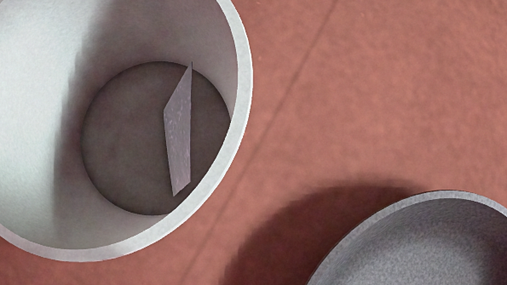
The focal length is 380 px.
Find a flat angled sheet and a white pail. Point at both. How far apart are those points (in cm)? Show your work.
Flat angled sheet: at (181, 95), depth ≈ 30.5 cm
White pail: at (63, 99), depth ≈ 35.7 cm
Offset across the image ≈ 12.6 cm
Depth offset = 35.7 - 30.5 = 5.2 cm
Total distance = √(offset across the image² + depth offset²) = √(12.6² + 5.2²) = 13.6 cm
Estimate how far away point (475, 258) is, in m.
0.34
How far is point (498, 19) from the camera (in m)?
0.35
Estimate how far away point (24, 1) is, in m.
0.24
